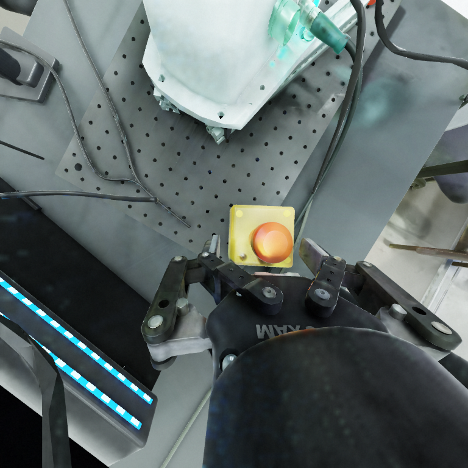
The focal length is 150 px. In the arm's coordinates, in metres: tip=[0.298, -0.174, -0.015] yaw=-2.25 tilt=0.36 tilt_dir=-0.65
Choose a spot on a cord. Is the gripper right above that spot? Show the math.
Cord: pixel (6, 43)
Going straight down, the gripper lands at: (254, 236)
Offset right in the picture ≈ -0.328 m
Offset up in the picture ≈ 0.235 m
Picture right, in the arm's axes = (cos(yaw), sin(yaw)) = (cos(-2.25), sin(-2.25)) = (-0.628, -0.778)
Picture up, in the arm's axes = (-sin(yaw), cos(yaw)) = (0.778, -0.628)
Move = offset right × picture right + offset up × picture up = -0.328 × (-0.628, -0.778) + 0.235 × (0.778, -0.628) = (0.389, 0.108) m
Target = tip + move = (0.298, -0.174) + (0.389, 0.108) = (0.687, -0.066) m
Length of the move = √(0.389² + 0.108²) = 0.404 m
Lined up (within 0.02 m)? 0.404 ≥ 0.02, so no
